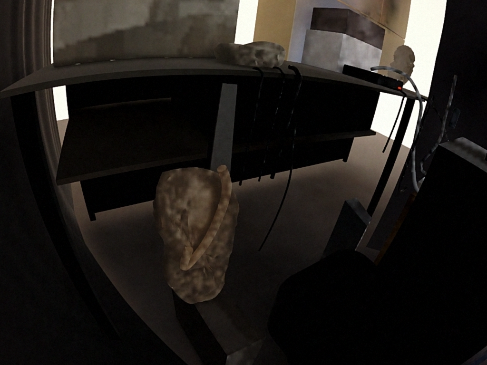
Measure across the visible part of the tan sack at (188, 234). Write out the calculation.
Real span ~ 10.8 cm
Edges: (163, 239), (234, 227)
Span in the image = sqrt((234 - 163)**2 + (239 - 227)**2) = 72 px
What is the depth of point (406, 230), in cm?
18.1
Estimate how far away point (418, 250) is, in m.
0.17
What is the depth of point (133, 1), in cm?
35.9
